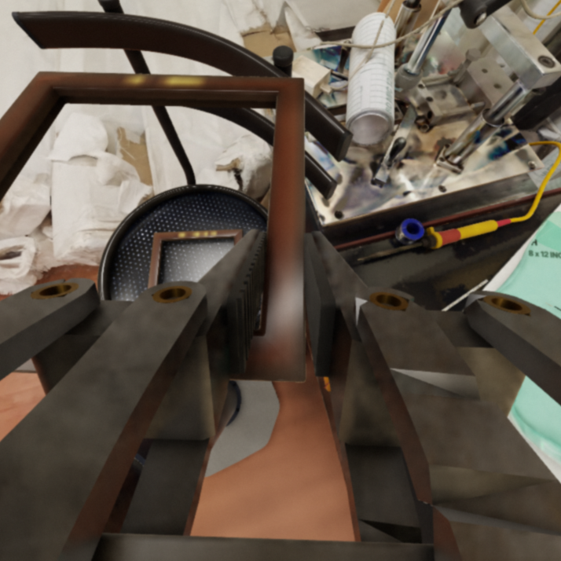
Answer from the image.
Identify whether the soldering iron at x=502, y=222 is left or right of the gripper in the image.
Right.
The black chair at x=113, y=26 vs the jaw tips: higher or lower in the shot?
Higher.
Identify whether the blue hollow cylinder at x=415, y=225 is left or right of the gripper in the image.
Right.
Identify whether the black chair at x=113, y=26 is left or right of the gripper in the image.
Left.
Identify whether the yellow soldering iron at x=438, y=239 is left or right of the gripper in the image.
Right.
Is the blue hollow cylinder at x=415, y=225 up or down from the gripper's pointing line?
Down.
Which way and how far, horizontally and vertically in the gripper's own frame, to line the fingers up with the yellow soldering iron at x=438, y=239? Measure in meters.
Right by 0.188 meters; down by 0.043 meters.
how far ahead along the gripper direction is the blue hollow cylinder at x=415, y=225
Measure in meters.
0.210 meters.
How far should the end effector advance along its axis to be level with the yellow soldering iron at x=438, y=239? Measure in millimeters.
195 millimeters.
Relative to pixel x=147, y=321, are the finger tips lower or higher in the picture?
Higher.
